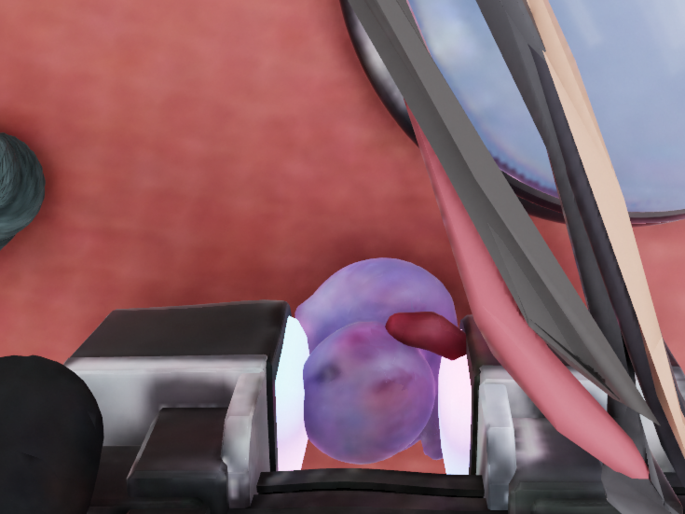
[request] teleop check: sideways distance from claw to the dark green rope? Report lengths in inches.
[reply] left 2.3
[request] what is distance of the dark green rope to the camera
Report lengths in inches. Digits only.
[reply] 6.8
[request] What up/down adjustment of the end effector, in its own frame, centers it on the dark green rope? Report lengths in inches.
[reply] up 1.0
